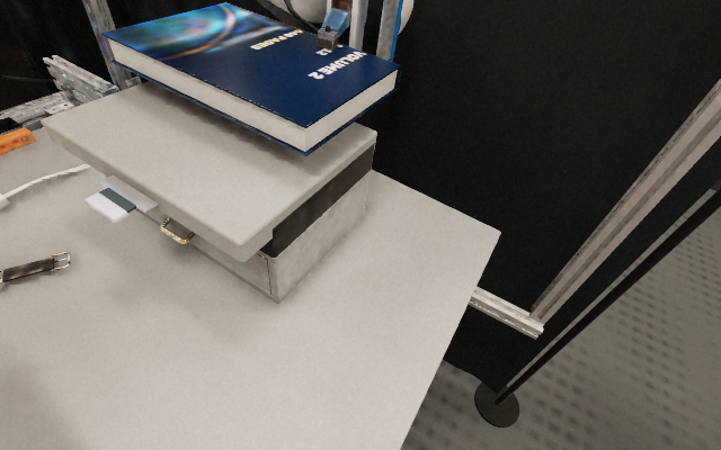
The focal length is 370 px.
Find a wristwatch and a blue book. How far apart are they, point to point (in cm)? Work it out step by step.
Wristwatch: at (28, 270), depth ≈ 34.6 cm
Blue book: at (283, 101), depth ≈ 28.4 cm
Gap in the image plane ≈ 29.0 cm
Depth gap = 34.6 - 28.4 = 6.2 cm
Straight-line distance = sqrt(gap in the image plane^2 + depth gap^2) = sqrt(29.0^2 + 6.2^2) = 29.7 cm
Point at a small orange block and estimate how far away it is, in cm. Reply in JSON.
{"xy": [16, 136], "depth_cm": 47.0}
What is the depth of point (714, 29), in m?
0.446
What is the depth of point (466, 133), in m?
0.693
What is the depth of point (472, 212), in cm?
77.3
